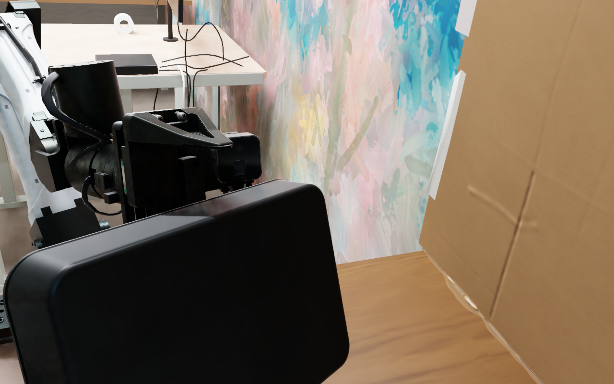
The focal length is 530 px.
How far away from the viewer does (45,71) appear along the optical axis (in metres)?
0.582

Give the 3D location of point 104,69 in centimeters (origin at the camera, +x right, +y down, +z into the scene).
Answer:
(-17.6, -10.6, 45.8)

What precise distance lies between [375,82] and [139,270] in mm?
875

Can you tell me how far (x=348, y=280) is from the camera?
0.867 meters

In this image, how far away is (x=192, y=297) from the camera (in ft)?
1.161

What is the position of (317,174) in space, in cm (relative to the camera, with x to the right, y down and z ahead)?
(3.1, -5.1, 149.9)

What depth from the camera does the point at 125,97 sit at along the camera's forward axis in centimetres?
170.2

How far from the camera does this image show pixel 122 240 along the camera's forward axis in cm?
33.0

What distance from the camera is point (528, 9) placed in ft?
2.218

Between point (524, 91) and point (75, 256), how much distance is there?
1.962 feet

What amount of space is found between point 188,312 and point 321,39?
1152mm

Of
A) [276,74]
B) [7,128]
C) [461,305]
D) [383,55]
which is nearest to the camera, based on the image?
[7,128]

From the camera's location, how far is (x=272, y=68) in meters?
1.850

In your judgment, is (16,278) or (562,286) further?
(562,286)

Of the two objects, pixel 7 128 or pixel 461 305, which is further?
pixel 461 305

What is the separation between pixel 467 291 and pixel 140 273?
25.47 inches

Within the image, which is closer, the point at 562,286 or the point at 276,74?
the point at 562,286

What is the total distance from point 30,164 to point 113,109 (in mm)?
241

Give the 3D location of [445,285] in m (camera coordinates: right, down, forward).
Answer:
(0.231, 0.156, 0.876)

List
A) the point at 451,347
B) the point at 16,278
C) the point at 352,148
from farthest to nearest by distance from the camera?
the point at 352,148, the point at 451,347, the point at 16,278

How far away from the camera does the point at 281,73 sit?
1.751 meters

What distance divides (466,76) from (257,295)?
1.826ft

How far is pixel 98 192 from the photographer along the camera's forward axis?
46.9 centimetres
